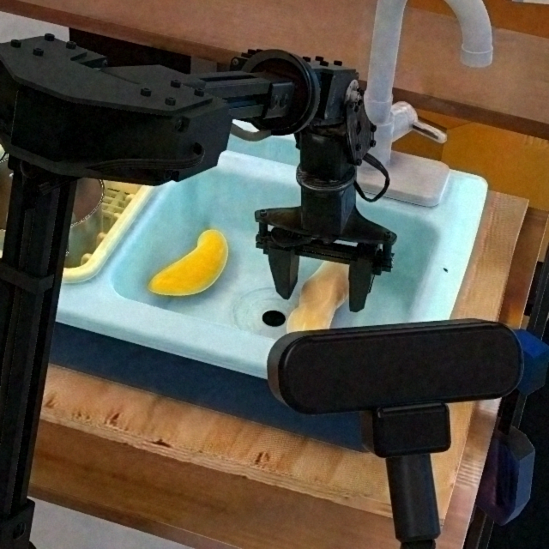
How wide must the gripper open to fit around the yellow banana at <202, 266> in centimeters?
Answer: Roughly 2.9 cm.
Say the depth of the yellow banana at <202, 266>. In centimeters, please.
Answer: Roughly 87.3 cm.
